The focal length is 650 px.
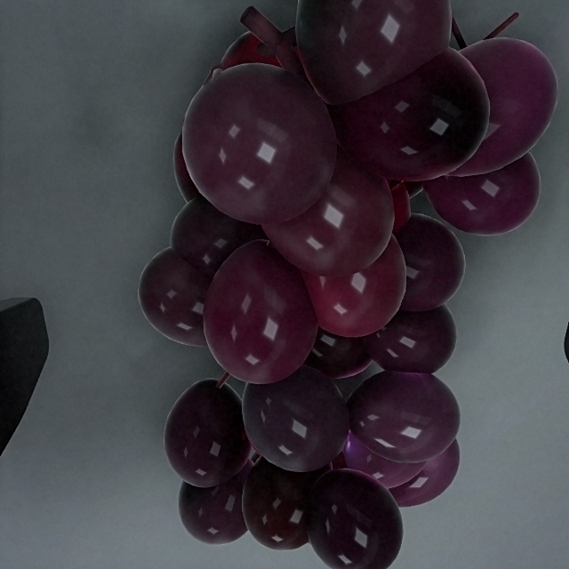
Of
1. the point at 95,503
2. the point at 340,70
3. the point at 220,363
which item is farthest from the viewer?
the point at 95,503

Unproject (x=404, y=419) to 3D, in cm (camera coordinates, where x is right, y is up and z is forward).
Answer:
(2.0, -2.2, 10.8)

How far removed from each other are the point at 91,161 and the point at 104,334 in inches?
1.62

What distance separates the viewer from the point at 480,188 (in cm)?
9.6

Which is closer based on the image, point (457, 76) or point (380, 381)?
point (457, 76)

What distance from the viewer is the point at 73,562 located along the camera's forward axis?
190 millimetres

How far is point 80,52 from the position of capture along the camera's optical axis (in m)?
0.105

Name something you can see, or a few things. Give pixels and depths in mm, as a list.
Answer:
- dark purple grapes (384,90): 72 mm

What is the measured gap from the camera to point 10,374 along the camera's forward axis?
0.307 feet

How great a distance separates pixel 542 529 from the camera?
21.3 centimetres

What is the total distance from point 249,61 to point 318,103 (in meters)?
0.016

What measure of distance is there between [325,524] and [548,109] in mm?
72

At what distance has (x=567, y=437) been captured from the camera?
0.606ft

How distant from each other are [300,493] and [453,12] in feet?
0.283

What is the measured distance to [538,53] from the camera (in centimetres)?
8.6

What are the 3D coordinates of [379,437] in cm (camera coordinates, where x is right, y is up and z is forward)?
(1.6, -2.6, 10.9)

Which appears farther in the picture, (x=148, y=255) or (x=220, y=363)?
(x=148, y=255)

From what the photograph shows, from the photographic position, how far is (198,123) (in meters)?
0.069
